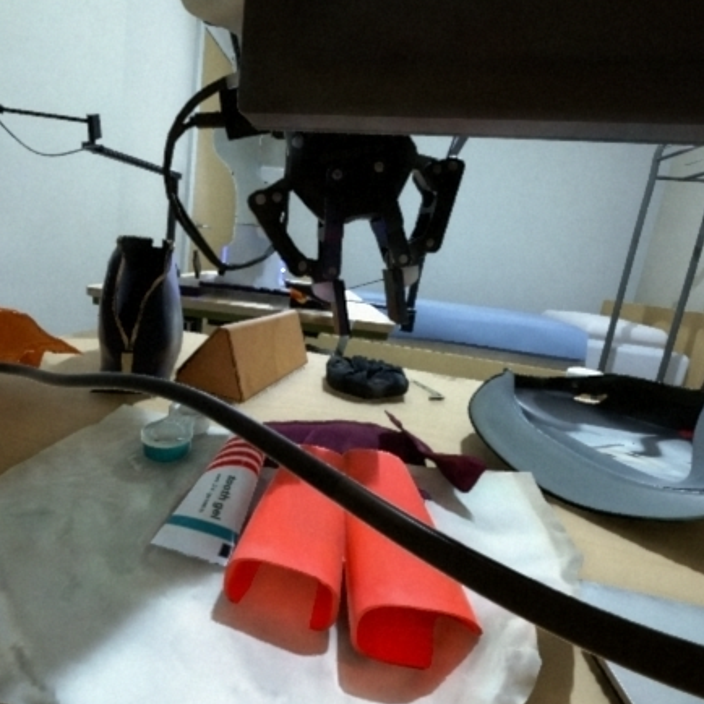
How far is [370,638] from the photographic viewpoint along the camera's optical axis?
0.460 ft

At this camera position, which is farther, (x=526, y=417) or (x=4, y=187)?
(x=4, y=187)

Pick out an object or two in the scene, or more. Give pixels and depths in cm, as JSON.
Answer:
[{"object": "grey cap", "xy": [672, 471], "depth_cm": 34.0}, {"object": "navy pouch", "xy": [151, 304], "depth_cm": 27.3}, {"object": "black cable", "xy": [635, 639], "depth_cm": 6.5}, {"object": "small toothpaste", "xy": [203, 516], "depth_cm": 16.5}]

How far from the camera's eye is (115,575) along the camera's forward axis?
136mm

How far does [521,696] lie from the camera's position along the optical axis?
0.112m

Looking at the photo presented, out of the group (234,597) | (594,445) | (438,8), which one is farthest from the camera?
(594,445)

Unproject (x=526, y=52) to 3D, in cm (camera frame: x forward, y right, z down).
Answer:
(8.8, 3.6, -6.7)

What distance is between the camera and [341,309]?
0.251 meters

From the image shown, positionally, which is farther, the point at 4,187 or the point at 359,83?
the point at 4,187

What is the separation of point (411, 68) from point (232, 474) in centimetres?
17.6

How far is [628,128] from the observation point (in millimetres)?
96

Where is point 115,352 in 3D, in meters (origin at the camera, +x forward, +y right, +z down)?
(0.268, -0.186, -0.001)

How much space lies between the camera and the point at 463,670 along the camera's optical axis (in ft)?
0.417

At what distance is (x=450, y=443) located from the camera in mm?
321

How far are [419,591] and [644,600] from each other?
108 millimetres

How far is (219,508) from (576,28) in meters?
0.194

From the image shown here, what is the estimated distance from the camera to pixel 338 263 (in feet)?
0.786
